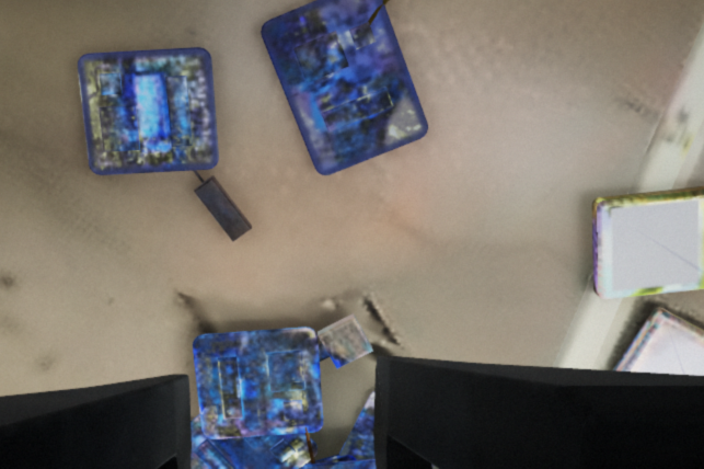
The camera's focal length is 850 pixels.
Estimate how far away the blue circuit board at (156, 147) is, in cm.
21.4
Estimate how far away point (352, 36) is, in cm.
20.4
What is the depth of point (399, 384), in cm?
10.0
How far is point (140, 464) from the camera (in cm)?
8.9
